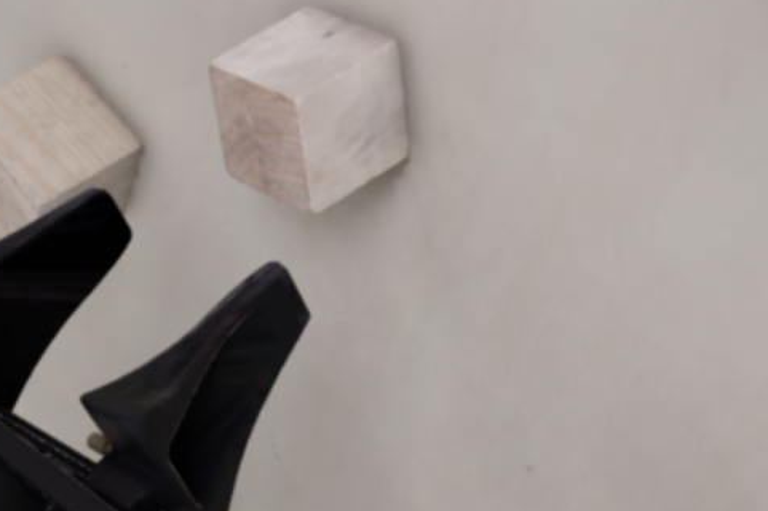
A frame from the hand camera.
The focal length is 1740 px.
What would you say the width of the wooden cube at 289,131 is?
[1] 0.059m [2] 0.011m [3] 0.033m [4] 0.019m
1
